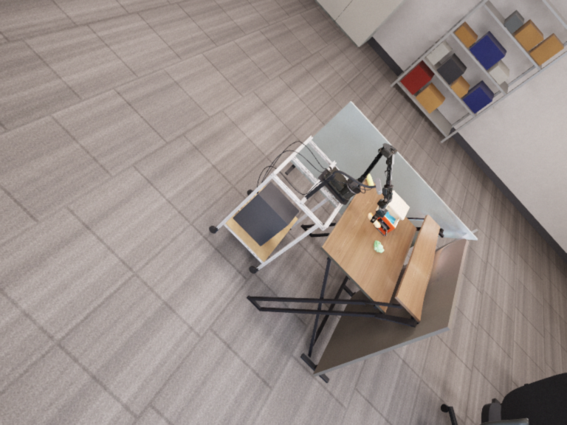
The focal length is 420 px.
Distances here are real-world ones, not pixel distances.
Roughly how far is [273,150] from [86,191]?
5.149 feet

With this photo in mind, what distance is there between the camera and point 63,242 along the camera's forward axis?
212.0cm

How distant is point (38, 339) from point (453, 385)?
296.6 centimetres

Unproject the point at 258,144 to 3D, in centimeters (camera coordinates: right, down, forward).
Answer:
(-19.7, -53.9, 338.9)

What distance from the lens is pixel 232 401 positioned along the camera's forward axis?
223.5 centimetres

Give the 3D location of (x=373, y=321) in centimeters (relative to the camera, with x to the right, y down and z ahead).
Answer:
(53.2, 64.6, 251.8)

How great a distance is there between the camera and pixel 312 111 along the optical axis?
411.4 cm

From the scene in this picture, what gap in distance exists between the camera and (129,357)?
204.1cm

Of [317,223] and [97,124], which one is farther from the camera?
[97,124]

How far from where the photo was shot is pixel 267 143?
3.464 m

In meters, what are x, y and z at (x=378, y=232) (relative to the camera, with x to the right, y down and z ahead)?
(0.558, 0.115, 2.494)

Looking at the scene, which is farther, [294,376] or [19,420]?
[294,376]

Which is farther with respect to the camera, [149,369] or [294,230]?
[294,230]

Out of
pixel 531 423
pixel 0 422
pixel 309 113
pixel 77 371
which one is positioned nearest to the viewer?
pixel 0 422

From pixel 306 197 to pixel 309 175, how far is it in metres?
0.206

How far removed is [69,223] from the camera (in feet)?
7.174

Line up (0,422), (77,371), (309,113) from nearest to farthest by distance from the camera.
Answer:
(0,422) → (77,371) → (309,113)

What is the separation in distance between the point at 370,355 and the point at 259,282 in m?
0.839

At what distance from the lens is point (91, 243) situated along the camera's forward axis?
220.2cm

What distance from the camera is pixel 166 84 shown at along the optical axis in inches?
122.19

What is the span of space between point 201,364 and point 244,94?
2.261 meters

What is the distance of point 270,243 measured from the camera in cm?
270.7

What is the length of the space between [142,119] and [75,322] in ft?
4.590
